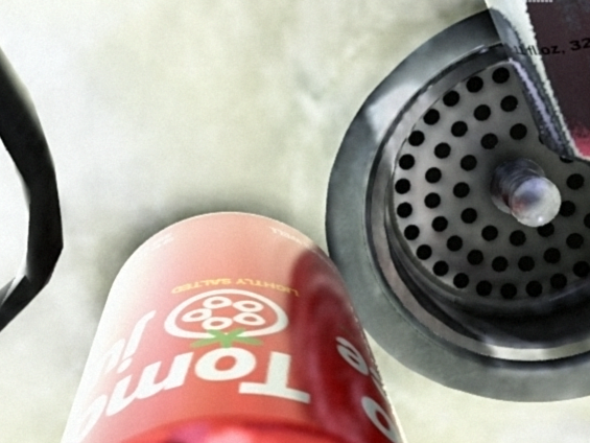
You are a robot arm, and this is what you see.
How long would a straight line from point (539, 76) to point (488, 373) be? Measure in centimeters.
9.7cm

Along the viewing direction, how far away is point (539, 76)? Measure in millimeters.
170mm

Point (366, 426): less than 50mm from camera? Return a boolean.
false

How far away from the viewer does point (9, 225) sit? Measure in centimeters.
21.3cm

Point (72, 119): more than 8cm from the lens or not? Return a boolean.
true

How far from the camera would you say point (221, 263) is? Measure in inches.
6.8in

